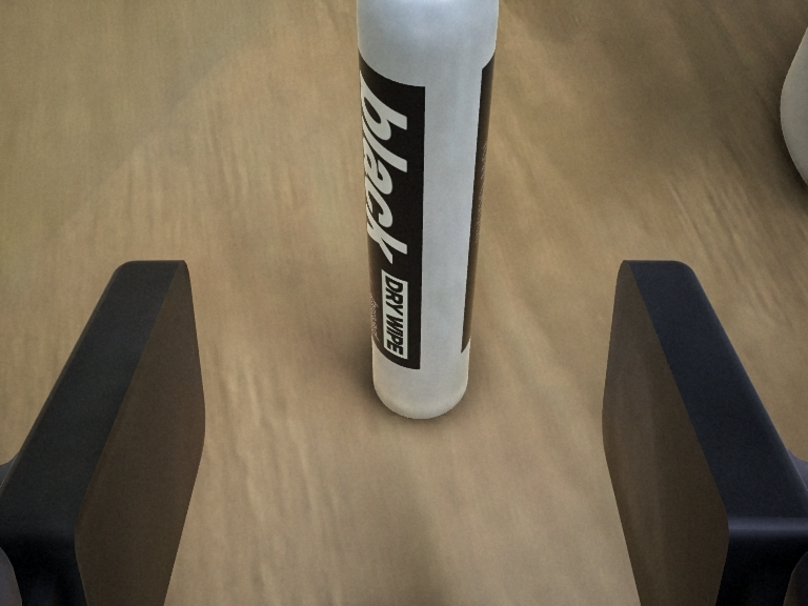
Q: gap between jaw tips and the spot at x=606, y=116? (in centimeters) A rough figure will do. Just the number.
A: 14
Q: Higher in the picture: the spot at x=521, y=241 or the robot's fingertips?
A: the spot at x=521, y=241
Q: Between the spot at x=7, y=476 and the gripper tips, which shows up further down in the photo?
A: the spot at x=7, y=476
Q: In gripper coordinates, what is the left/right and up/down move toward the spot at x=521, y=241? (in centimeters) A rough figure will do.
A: right: 3 and down: 4
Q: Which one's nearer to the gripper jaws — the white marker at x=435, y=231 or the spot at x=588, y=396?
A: white marker at x=435, y=231
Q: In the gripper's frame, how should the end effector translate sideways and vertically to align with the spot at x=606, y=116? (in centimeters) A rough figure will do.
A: right: 5 and down: 2
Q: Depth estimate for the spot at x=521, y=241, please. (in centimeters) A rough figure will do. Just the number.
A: 20
